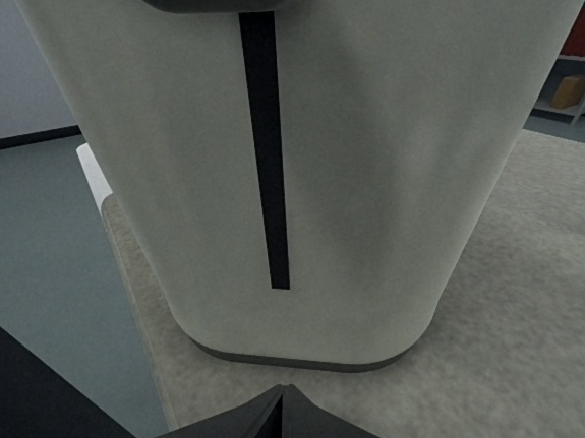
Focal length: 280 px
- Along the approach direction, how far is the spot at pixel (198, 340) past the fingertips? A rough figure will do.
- About 4 centimetres
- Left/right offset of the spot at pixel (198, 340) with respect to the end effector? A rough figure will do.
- Left 4 centimetres
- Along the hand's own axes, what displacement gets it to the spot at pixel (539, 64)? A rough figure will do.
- Right 6 centimetres, up 9 centimetres, forward 1 centimetre
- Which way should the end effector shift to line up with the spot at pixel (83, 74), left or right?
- Left
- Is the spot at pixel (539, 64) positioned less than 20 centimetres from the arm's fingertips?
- Yes
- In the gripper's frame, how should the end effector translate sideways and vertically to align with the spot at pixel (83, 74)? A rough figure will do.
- Left 4 centimetres, up 9 centimetres
